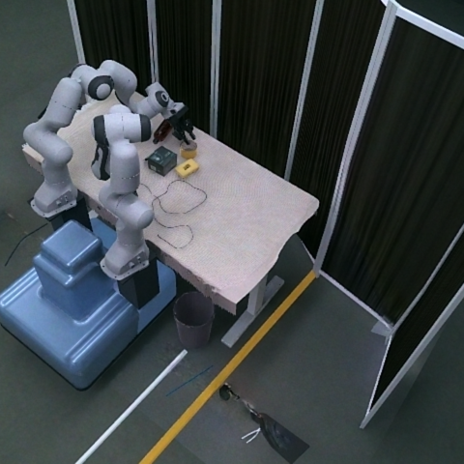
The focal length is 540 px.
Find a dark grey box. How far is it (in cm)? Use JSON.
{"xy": [164, 163], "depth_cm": 268.7}
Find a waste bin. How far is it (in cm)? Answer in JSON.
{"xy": [196, 330], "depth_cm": 272.9}
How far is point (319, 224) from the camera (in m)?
3.033
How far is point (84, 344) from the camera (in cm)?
251.4
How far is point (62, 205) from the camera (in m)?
2.556
